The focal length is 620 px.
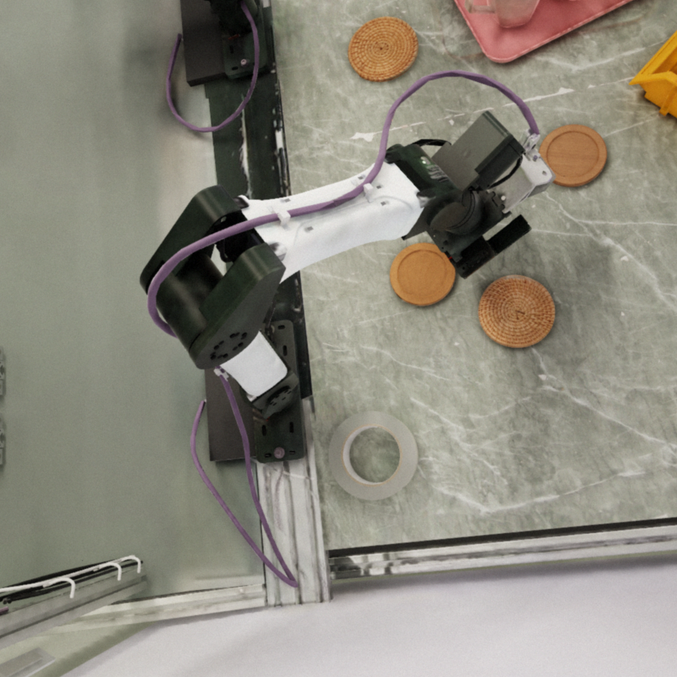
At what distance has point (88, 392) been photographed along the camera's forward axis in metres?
0.975

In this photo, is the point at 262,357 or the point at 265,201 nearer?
the point at 265,201

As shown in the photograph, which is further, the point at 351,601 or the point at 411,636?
the point at 351,601

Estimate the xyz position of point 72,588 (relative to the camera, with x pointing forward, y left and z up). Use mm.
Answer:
(704, 301, -283)

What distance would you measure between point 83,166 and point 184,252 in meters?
0.699

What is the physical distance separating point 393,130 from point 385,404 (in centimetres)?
41.4

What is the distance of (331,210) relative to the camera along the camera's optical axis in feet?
1.714

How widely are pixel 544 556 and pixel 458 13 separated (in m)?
0.803

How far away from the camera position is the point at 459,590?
813 millimetres

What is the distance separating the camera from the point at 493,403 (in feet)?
2.774

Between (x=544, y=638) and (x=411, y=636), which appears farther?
(x=411, y=636)

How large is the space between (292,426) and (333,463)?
0.286 feet

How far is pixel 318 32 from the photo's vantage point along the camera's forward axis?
39.36 inches

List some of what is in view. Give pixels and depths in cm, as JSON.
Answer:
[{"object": "ring", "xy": [354, 481], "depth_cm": 81.9}, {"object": "orange brown coaster", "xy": [414, 269], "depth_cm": 89.2}, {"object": "woven tan coaster", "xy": [387, 38], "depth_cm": 96.6}, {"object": "brown wooden coaster", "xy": [561, 146], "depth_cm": 88.2}]

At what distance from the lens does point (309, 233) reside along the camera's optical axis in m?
0.503

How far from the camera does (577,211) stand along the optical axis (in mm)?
868

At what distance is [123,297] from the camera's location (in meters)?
0.990

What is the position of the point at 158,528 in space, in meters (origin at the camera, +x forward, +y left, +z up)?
(0.910, 0.264, -0.279)
